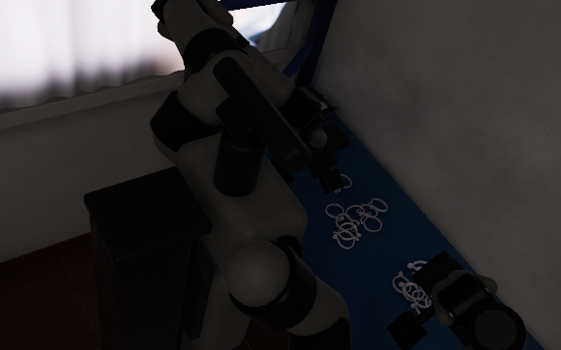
The spot at pixel (339, 42) sits 149.5cm from the camera.
The distance from the camera to the spot at pixel (517, 348) is 60.6cm.
Measured point to point, the spot at pixel (143, 335) and the spot at pixel (380, 317) are 56.3cm apart.
The distance from the spot at pixel (339, 42) to the spot at pixel (274, 182) is 85.8cm.
The spot at pixel (505, 101) has a depth from the camera of 111.5cm.
Of the spot at pixel (274, 182) and the spot at pixel (90, 293), the more distant from the viewpoint is the spot at pixel (90, 293).
The spot at pixel (380, 317) has a depth from the camera of 118.4cm.
